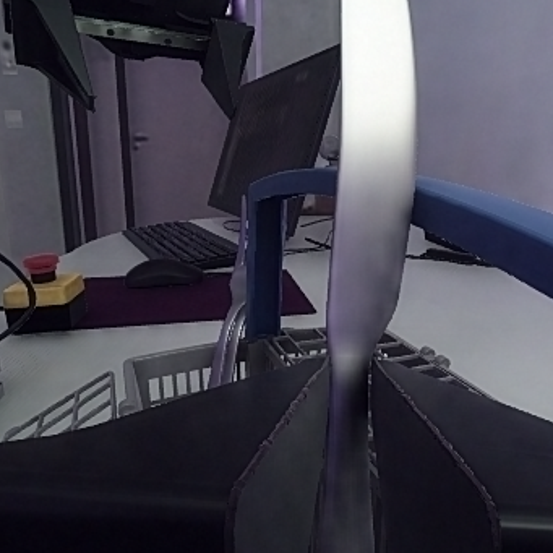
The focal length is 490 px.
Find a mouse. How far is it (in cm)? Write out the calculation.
Position in the image: (135, 278)
Endpoints: (125, 275), (200, 269)
Span in pixels = sqrt((200 - 125)**2 + (275 - 269)**2) = 75 px
Actual span ~ 11.7 cm
Depth = focal length * actual span / span in pixels = 490 * 11.7 / 75 = 76.4 cm
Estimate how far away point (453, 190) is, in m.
0.114
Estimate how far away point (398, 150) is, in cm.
11.6
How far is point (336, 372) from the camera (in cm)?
11.0
